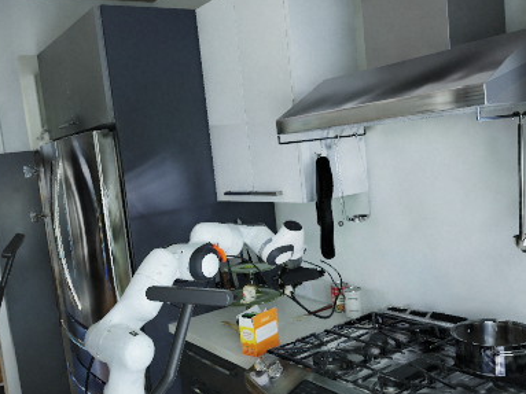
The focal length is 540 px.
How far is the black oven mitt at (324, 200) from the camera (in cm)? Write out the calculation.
Actual span ≈ 37.6 cm
Edge pixels: (323, 156), (326, 259)
Span in pixels = √((326 − 323)² + (259 − 156)²) = 103 px
Distance from the camera = focal length × actual span ÷ span in pixels = 540 × 37.6 ÷ 103 = 197.1 cm
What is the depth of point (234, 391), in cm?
202.0
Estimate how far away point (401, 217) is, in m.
2.026
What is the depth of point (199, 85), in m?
2.421
